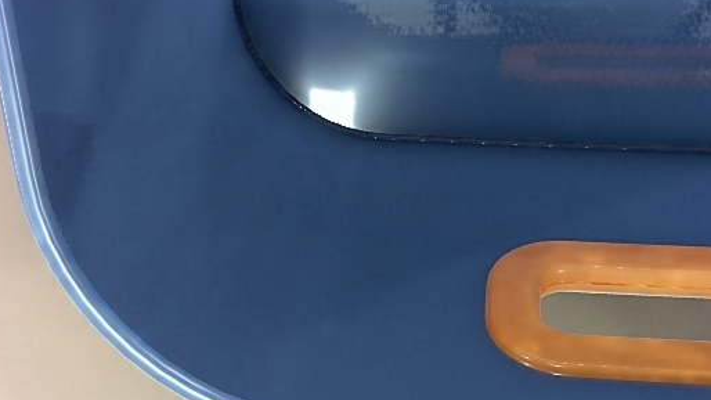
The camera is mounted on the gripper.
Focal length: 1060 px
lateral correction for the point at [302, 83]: Left
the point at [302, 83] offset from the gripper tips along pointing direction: 4 inches
